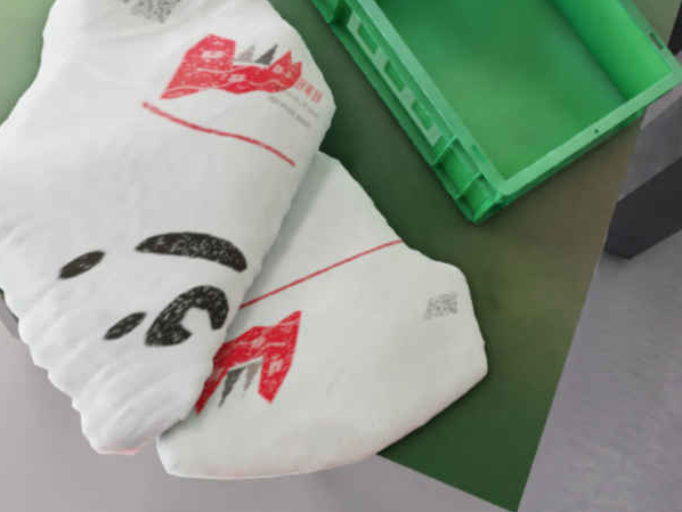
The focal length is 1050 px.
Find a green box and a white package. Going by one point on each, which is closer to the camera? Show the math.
Green box: at (427, 25), depth: about 132.9 cm
White package: at (199, 126), depth: about 114.4 cm
Comparison: 114.4 < 132.9
Closer: white package
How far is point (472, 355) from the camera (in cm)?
120.4
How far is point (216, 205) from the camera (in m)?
1.13
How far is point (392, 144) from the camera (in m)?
1.28
